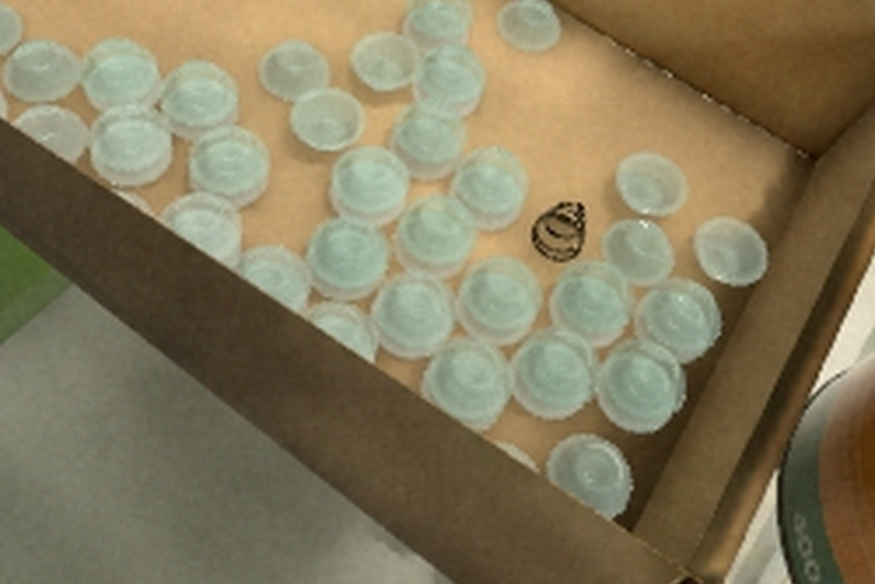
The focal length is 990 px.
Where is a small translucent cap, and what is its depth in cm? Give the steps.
Pixel: (477, 386)
Endpoints: (427, 377), (513, 377)
Apparent size = 513 - 427 = 86 px
Actual size ≈ 1.3 cm
Depth = focal length · actual size / apparent size = 990 · 1.3 / 86 = 15.0 cm
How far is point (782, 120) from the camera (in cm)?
19.4
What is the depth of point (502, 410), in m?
0.158
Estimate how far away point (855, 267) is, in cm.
13.5
